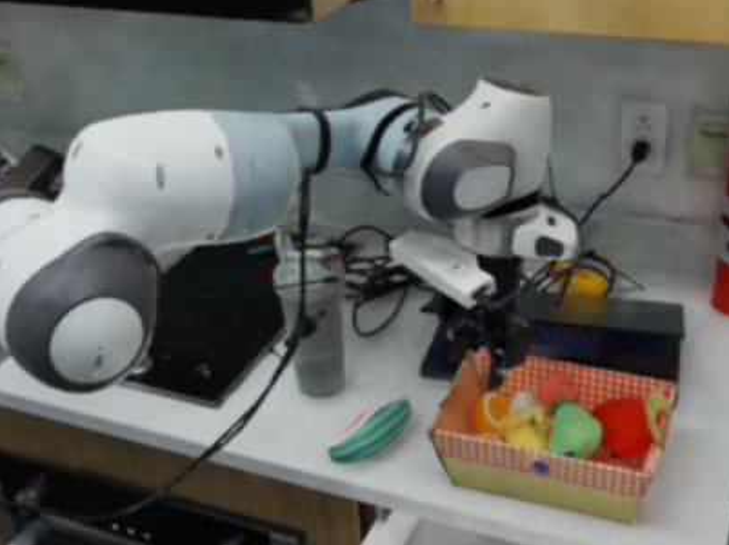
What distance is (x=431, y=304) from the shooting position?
1.376 m

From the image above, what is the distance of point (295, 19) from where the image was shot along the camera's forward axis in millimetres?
964

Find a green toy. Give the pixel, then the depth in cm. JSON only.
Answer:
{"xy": [568, 431], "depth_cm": 111.3}

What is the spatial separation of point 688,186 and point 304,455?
730 mm

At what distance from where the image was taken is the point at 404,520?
130.2cm

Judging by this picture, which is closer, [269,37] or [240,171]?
[240,171]

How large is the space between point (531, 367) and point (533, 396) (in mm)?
48

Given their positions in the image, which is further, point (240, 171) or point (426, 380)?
point (426, 380)

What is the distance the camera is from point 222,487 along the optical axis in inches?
53.64

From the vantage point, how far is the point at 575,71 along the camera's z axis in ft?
4.862

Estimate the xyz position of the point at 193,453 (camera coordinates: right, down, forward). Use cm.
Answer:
(-23.1, 24.6, 131.3)

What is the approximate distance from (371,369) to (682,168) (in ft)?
1.881

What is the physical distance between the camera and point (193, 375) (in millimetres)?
1424

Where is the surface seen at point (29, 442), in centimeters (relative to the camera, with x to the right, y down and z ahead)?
(-51.7, 26.4, 151.0)

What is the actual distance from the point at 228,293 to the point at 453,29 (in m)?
0.561

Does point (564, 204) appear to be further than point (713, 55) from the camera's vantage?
Yes

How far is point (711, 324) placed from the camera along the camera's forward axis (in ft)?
4.726

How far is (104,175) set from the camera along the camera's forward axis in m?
0.724
